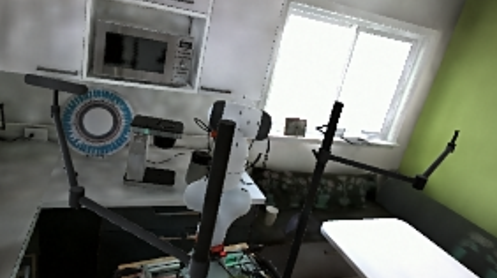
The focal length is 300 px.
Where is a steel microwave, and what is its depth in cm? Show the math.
Pixel: (133, 41)
Endpoints: (95, 45), (191, 59)
Apparent size = √((191 − 95)² + (59 − 45)²) = 97 px
True size ≈ 47.5 cm
Depth = focal length × true size ÷ apparent size = 300 × 47.5 ÷ 97 = 146.9 cm
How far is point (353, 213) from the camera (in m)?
2.539
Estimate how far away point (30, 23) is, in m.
1.338
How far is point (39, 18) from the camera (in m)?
1.341
